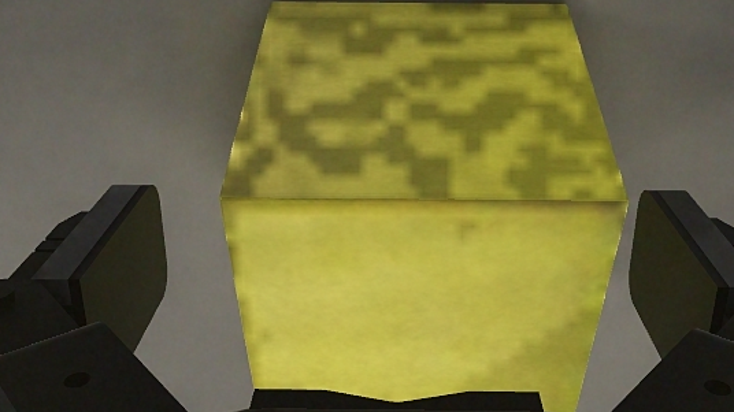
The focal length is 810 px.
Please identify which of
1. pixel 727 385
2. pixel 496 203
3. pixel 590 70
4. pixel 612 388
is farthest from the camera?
pixel 612 388

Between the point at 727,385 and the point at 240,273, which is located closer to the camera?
the point at 727,385

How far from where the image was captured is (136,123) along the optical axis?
17.9cm

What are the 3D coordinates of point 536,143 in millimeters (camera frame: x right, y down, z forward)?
(26, -10, 122)

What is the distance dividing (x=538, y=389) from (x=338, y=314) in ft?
0.129

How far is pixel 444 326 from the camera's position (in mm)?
131

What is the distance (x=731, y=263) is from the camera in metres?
0.113

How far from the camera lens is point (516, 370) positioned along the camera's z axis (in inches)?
5.43

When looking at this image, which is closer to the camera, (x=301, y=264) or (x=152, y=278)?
(x=301, y=264)

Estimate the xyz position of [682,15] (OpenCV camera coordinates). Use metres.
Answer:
(0.062, -0.037, 0.156)

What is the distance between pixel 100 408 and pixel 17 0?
0.112m

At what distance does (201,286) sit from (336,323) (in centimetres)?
9.0

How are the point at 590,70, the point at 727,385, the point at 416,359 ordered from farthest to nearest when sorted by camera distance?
1. the point at 590,70
2. the point at 416,359
3. the point at 727,385

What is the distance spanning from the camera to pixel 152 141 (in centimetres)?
18.2

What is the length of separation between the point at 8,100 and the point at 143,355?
0.287 ft

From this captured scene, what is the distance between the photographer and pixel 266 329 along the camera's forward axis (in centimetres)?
13.3

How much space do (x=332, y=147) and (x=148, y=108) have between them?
6.9cm

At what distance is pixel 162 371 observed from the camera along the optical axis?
23.8 cm

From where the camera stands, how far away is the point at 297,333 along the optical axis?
13.3 centimetres

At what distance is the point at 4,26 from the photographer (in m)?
0.164

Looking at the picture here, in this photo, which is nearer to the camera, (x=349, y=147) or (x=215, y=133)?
(x=349, y=147)

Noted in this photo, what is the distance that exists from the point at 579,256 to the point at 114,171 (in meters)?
0.114

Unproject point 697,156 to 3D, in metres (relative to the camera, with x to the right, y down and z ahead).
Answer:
(0.074, -0.011, 0.179)
